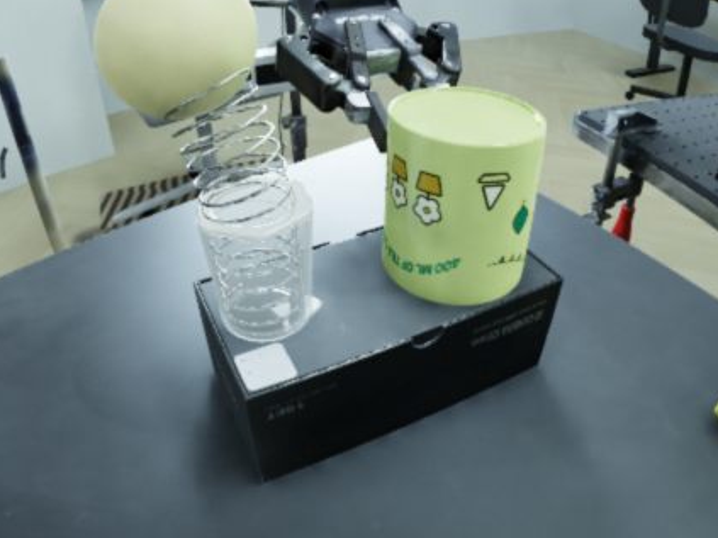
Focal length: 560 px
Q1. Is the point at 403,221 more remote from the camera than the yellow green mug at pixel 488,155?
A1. Yep

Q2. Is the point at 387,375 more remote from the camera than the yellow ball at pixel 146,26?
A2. Yep

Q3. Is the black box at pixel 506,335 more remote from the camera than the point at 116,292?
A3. Nope

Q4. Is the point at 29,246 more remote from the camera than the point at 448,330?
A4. Yep

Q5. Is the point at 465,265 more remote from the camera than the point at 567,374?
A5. Nope

